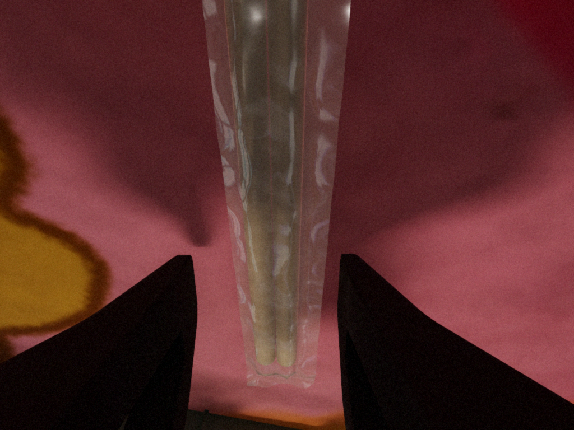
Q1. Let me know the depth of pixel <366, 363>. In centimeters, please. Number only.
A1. 7.7

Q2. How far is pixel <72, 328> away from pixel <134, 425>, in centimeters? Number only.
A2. 2.8

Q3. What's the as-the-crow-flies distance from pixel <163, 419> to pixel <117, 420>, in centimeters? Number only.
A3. 2.8

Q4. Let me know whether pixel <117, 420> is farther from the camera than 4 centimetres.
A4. yes

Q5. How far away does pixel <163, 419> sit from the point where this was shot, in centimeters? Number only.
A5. 9.0

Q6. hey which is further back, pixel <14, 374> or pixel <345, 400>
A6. pixel <345, 400>

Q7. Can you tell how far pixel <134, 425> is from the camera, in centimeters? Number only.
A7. 9.0

